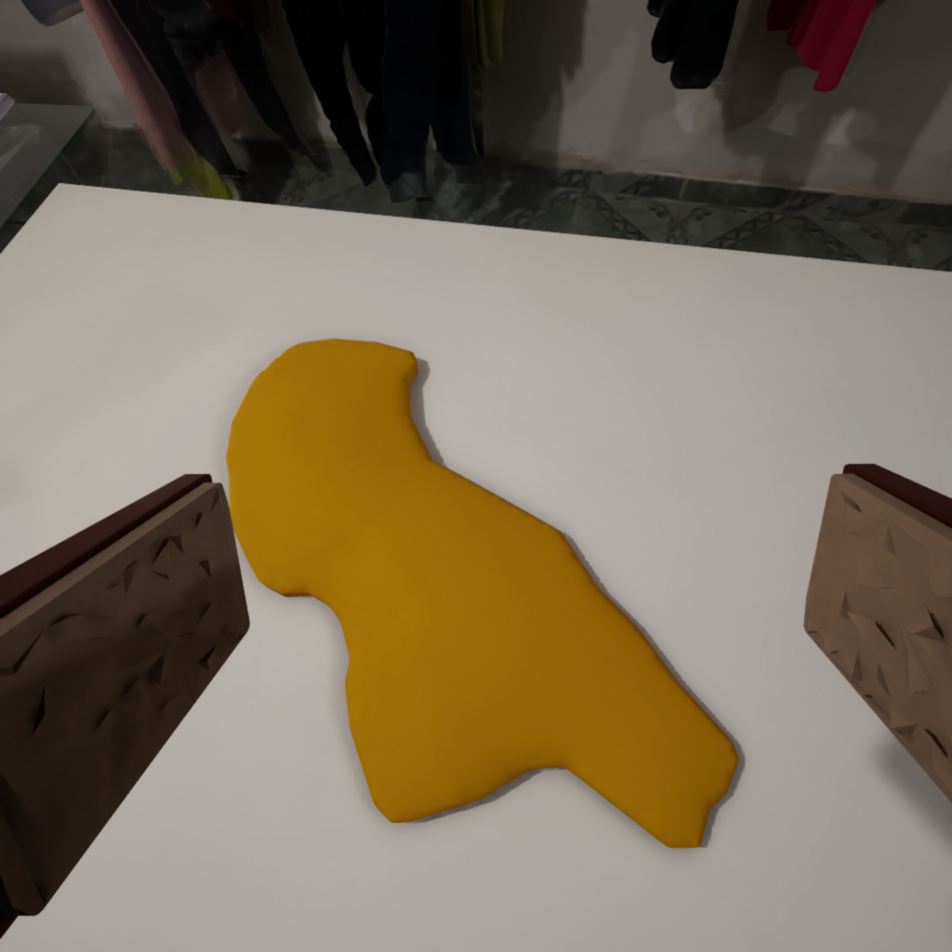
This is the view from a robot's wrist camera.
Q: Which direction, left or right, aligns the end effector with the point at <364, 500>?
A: left
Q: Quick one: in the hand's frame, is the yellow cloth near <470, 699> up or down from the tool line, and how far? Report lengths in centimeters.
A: down: 16.7 centimeters
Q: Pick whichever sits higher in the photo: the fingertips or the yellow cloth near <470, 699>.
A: the fingertips
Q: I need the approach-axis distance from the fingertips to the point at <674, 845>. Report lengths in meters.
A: approximately 0.129 meters
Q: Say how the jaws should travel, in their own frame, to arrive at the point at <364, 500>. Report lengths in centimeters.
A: left: 8.4 centimeters, then down: 8.9 centimeters, then forward: 23.7 centimeters
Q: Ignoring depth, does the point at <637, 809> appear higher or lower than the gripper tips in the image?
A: lower
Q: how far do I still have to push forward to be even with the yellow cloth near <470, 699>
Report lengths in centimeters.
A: approximately 16.2 centimeters
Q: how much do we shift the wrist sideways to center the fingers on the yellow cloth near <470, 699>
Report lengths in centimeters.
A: left: 1.6 centimeters
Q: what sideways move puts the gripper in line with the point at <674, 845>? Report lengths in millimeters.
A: right: 82 millimeters
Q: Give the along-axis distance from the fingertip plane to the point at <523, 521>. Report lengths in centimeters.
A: approximately 24.1 centimeters
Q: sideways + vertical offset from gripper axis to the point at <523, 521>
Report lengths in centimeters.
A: right: 1.1 centimeters, then down: 10.2 centimeters
